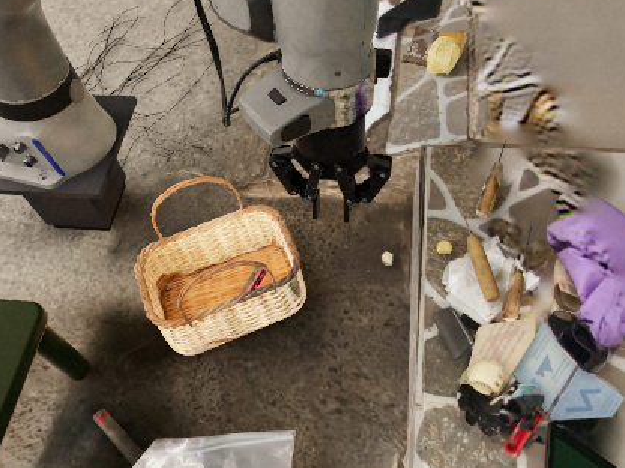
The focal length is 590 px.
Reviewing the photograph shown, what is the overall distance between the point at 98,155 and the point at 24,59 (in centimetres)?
19.3

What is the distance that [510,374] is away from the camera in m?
0.691

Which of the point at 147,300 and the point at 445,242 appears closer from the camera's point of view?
the point at 445,242

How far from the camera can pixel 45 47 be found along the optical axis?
759mm

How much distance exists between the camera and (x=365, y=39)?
0.498 meters

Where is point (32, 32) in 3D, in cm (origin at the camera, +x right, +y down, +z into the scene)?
(-34.0, -24.6, 72.4)

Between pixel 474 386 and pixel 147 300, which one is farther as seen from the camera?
pixel 147 300

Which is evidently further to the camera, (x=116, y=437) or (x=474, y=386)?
(x=116, y=437)

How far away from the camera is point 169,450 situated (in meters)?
0.702

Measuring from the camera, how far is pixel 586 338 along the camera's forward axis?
2.292 feet

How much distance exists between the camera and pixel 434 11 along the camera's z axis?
1.056 m

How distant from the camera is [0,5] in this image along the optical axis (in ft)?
2.036

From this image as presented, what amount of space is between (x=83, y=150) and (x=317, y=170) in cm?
42.4

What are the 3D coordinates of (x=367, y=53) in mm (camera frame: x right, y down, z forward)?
(49, -160, 518)

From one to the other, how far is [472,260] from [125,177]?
2.168 feet

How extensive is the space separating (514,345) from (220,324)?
41.4 centimetres

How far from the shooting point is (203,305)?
96.4 centimetres
